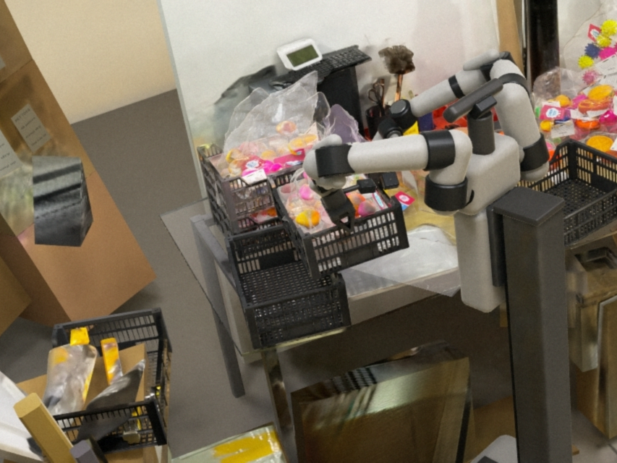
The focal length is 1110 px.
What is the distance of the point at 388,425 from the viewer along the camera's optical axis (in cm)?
334.6

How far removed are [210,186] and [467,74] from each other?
1.00 meters

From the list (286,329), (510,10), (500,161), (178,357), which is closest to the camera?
(500,161)

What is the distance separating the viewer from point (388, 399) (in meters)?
3.30

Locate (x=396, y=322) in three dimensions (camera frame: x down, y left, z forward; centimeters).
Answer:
(35.3, -34.3, 429.2)

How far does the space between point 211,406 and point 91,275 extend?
758 mm

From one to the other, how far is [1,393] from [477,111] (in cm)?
130.0

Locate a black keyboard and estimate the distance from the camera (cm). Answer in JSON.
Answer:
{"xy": [334, 64], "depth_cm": 366.0}

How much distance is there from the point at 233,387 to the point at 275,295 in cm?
92.8

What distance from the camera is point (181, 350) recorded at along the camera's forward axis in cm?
435.1

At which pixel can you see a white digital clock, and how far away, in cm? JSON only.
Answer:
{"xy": [294, 53], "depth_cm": 364.2}

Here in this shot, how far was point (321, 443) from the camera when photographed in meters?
3.27

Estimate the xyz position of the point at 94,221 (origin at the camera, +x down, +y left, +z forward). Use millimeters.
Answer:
(-41, 845, 4369)

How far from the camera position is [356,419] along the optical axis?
3.28m

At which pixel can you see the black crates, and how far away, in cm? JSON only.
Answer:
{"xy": [311, 321], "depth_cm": 299.3}

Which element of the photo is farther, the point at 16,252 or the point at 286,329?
the point at 16,252

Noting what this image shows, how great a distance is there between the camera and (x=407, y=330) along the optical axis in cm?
423.4

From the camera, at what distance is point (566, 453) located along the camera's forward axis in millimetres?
2888

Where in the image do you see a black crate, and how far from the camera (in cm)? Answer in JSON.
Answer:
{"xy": [350, 258], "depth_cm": 294.7}

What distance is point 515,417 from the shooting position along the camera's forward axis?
9.417ft

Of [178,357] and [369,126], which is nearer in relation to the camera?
[369,126]
